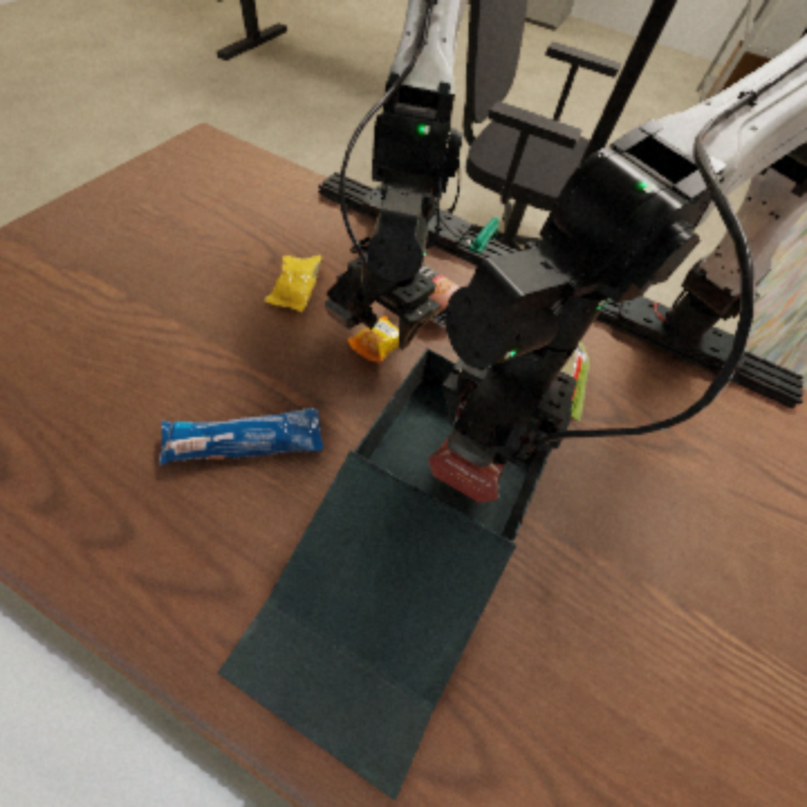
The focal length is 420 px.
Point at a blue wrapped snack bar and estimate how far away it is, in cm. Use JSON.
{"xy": [249, 442], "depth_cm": 50.8}
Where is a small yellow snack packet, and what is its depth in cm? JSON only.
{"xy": [375, 337], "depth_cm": 61.9}
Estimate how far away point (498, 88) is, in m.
1.437
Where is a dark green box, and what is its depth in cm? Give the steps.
Location: (344, 669)
Endpoints: (314, 515), (481, 615)
Apparent span = √((481 - 314)² + (615 - 515)²) = 195 px
Real span ≈ 20.1 cm
Depth = focal length · real span / apparent span = 420 · 20.1 / 195 = 43.3 cm
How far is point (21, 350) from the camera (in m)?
0.575
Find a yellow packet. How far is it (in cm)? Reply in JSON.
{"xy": [297, 283], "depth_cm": 66.7}
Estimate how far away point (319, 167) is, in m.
2.159
